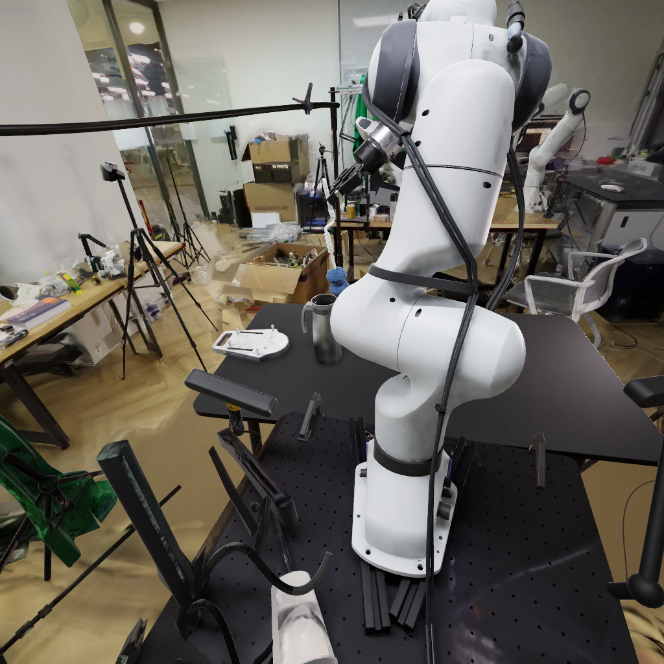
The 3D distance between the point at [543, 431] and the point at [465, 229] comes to 76.9 cm.
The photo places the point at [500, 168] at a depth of 35.6 cm.
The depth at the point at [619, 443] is 85.1 cm.
